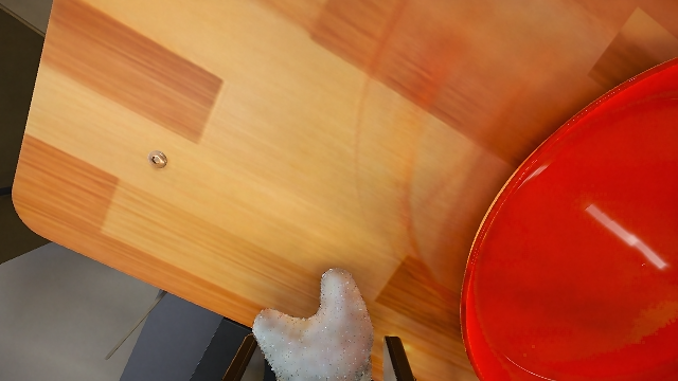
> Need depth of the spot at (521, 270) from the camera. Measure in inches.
4.5 inches.
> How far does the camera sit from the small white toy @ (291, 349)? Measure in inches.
3.3 inches.
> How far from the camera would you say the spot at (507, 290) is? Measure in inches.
4.6 inches.
